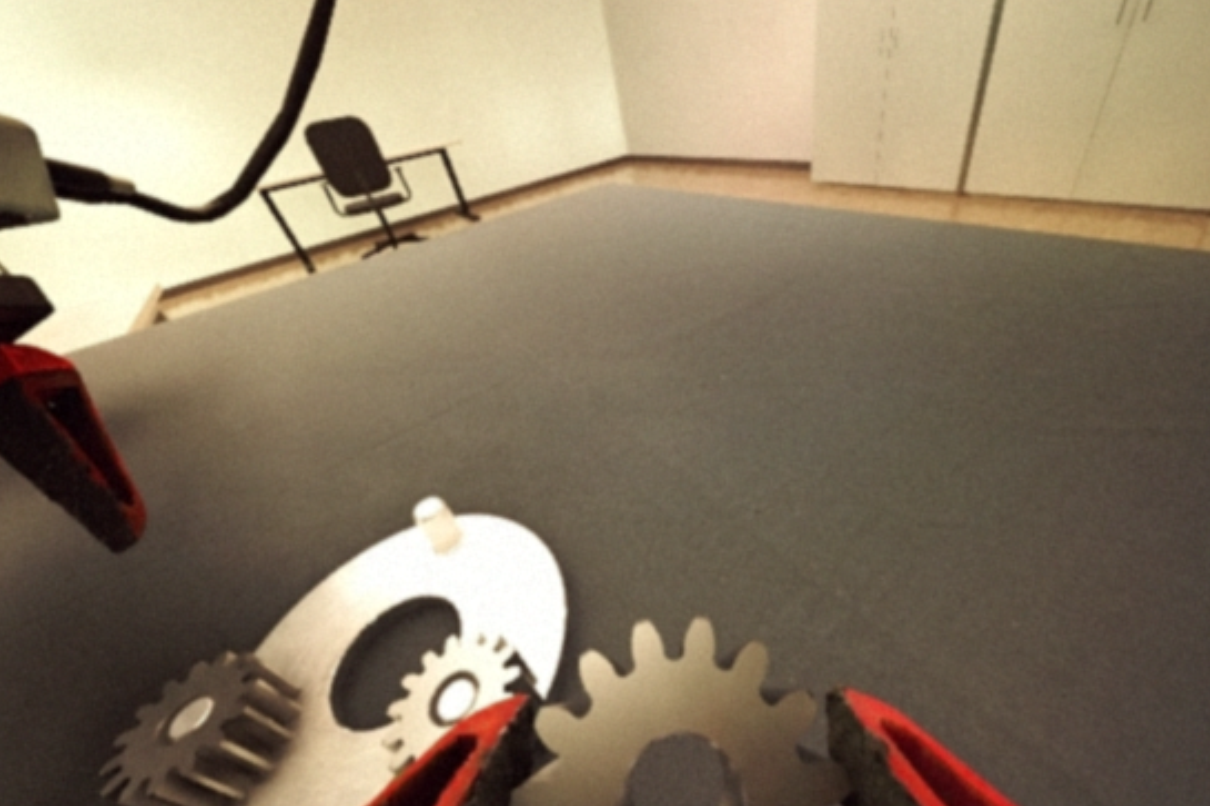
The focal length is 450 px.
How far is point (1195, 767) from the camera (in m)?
0.130
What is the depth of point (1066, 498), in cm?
20.5
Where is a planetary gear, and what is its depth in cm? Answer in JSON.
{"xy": [225, 751], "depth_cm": 14.4}
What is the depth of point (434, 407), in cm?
34.4
